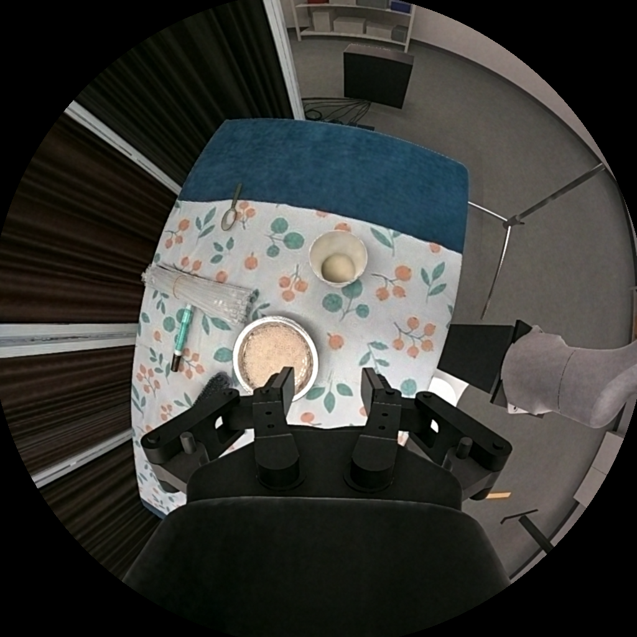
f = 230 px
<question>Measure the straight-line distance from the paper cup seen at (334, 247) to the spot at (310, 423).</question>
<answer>29cm.</answer>
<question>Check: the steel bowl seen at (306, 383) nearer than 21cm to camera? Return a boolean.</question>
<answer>False</answer>
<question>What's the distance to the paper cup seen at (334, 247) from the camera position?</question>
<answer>32cm.</answer>
